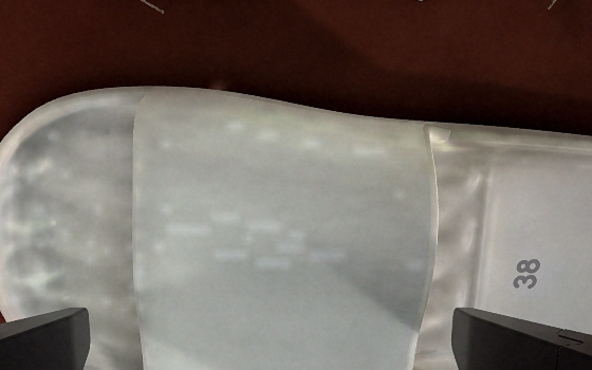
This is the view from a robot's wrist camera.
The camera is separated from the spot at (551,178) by two hundred thirty-three millimetres.
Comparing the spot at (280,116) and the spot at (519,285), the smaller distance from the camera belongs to the spot at (280,116).
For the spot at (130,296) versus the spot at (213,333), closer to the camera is the spot at (213,333).
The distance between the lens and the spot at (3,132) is two hundred thirteen millimetres.
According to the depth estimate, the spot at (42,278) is two hundred eighteen millimetres from the camera.
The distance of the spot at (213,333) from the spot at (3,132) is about eighty-four millimetres.
